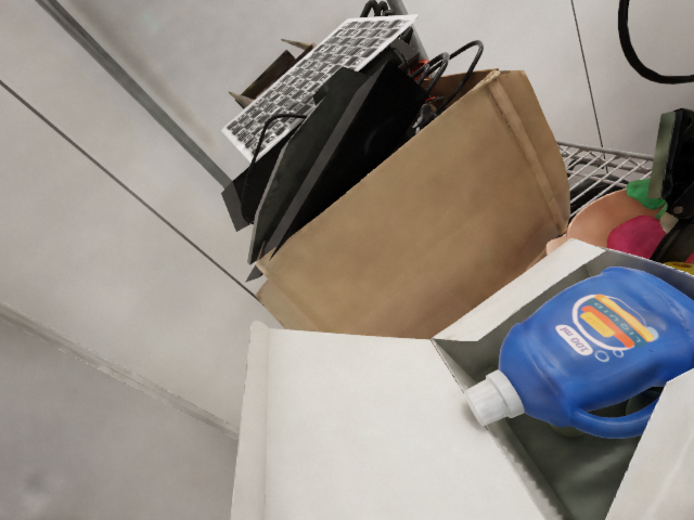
Find the distance between the surface at 68,250 and the camera.
Roughly 765 mm.
Check the photo: how much farther is the surface at 447,257 than the blue bottle seen at 575,348?
Roughly 195 mm.
distance the blue bottle seen at 575,348 and the surface at 578,408
Roughly 29 mm.
How much distance separates the camera from the surface at 243,179?
Roughly 493 mm.
